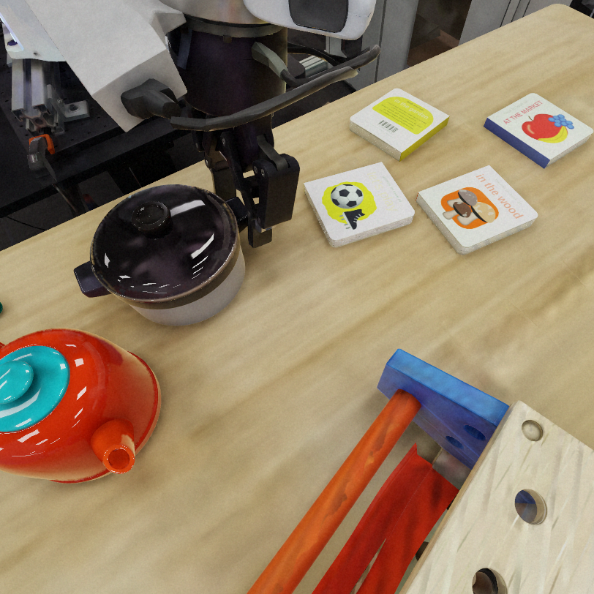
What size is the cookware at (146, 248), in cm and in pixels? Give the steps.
Actual size ≈ 12.5 cm
Edges: (91, 267), (236, 219)
Size in the image = √((236 − 91)² + (267 − 219)²) = 153 px
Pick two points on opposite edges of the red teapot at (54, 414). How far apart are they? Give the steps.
Actual size ≈ 10.4 cm
Edges: (52, 481), (58, 327)
Size in the image = √((58 − 52)² + (481 − 327)²) = 154 px
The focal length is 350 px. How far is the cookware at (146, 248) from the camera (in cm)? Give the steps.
Depth = focal length × actual size ÷ size in the image = 350 × 12.5 ÷ 153 = 28.6 cm
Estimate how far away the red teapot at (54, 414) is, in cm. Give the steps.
Depth = focal length × actual size ÷ size in the image = 350 × 10.4 ÷ 154 = 23.6 cm
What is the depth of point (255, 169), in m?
0.255
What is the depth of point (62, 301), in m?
0.354
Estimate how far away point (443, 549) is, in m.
0.159
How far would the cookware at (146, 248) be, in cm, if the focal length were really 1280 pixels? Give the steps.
Depth = focal length × actual size ÷ size in the image = 1280 × 12.5 ÷ 153 = 104.6 cm
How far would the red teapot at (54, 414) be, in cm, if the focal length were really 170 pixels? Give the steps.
Depth = focal length × actual size ÷ size in the image = 170 × 10.4 ÷ 154 = 11.5 cm
